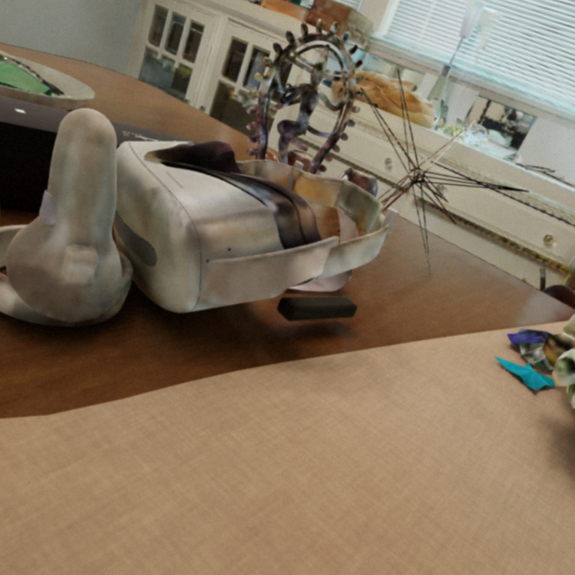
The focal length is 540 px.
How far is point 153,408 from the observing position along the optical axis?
0.293m

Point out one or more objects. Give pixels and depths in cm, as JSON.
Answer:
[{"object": "vr headset", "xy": [259, 222], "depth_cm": 34.9}, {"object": "openwork ornament", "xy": [285, 132], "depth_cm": 61.3}, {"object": "wire star ornament", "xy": [408, 187], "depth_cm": 67.3}]

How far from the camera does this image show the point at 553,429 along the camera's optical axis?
419 millimetres

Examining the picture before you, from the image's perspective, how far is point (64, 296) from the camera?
12.12 inches

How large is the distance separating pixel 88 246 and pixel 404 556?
23.0cm

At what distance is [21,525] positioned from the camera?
21.2cm

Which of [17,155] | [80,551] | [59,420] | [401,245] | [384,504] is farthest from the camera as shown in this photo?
[401,245]

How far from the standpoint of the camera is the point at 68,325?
0.329 meters

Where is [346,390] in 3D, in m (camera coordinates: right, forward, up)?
(0.041, 0.371, -0.070)

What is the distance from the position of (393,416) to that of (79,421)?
0.644 feet

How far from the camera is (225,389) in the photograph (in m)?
0.327

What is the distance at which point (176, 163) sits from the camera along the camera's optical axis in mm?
375

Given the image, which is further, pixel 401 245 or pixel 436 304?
pixel 401 245

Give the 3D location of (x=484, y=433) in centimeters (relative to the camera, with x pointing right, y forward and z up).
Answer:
(13.9, 38.1, -10.3)

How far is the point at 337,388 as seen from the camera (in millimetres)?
370

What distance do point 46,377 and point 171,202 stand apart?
0.398ft

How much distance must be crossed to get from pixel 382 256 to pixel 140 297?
1.185 feet

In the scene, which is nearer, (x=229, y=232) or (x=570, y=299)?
(x=229, y=232)
